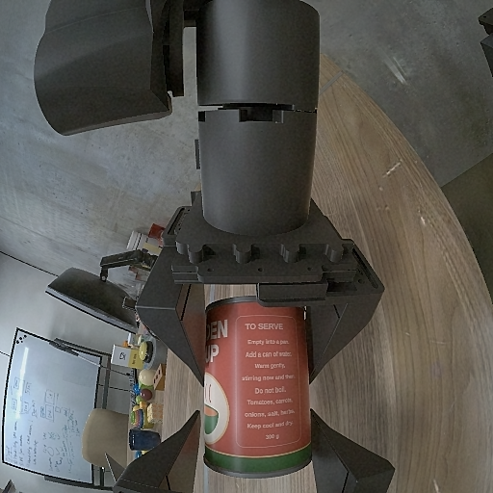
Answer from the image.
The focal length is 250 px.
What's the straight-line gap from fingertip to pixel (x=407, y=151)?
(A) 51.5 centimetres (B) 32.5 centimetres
(B)
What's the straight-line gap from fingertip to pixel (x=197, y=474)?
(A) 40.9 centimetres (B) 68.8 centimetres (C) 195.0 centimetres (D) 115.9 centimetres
(A)
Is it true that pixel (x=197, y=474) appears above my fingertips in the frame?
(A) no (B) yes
(A)
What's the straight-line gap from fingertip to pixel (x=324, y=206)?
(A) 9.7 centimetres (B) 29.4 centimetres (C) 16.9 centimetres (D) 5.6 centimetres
(B)
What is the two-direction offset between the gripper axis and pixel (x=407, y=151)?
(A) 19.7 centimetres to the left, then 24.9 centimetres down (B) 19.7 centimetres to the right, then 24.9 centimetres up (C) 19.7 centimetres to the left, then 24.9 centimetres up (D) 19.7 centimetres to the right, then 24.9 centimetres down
(B)
